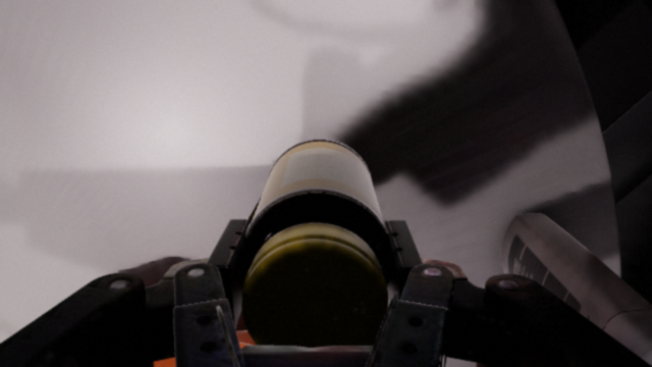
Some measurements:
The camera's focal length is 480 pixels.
Operator: How far from point [485, 234] is point [509, 169] (meters)?
Robot: Roughly 0.040 meters
Operator: So how far away from us is point [276, 365] in this picture (meters)?
Robot: Roughly 0.094 meters
Operator: What's the z-distance of point [466, 188] from the camera (meters)?
Robot: Roughly 0.263 meters
Operator: Of point [271, 326] and point [567, 267], which sits deeper in the scene?
Robot: Point [567, 267]
